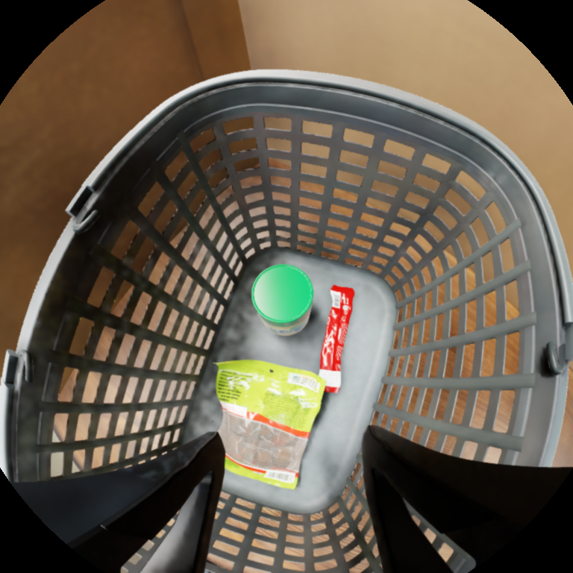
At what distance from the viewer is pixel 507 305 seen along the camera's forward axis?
33.2cm

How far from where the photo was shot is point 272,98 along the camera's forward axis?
147 mm

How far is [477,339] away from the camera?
0.429 feet

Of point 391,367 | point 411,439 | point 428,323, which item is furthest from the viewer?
point 428,323

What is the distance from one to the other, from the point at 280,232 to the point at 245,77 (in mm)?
279

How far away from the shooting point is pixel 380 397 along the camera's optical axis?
0.974ft

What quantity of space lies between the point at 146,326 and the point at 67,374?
38.7 centimetres

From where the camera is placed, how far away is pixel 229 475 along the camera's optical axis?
24.1cm

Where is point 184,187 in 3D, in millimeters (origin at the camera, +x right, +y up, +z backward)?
(-179, 174, -359)

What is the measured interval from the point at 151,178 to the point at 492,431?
0.914 feet

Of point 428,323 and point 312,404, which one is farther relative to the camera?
point 428,323

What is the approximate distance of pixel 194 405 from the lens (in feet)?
0.896

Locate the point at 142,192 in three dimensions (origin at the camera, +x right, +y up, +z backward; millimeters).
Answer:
(-99, 65, -131)

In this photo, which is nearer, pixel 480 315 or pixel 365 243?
pixel 480 315

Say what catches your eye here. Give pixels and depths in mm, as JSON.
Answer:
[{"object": "grey plastic basket", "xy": [65, 306], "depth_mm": 91}, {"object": "jar", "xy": [286, 333], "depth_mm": 285}]

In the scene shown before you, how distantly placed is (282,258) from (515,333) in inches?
19.77

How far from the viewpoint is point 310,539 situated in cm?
15.0

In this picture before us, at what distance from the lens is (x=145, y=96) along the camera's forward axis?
19.6cm
